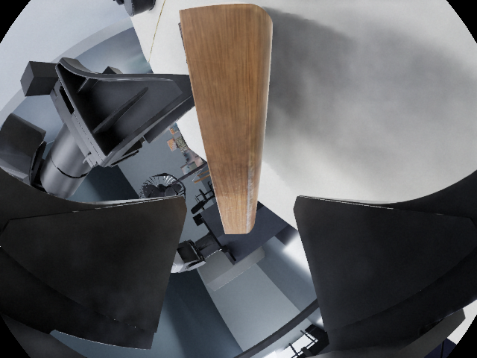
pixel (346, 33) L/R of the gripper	right
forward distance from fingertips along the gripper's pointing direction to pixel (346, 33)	3.2 centimetres
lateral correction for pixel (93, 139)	left: 9.9 centimetres
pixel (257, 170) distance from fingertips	2.0 centimetres
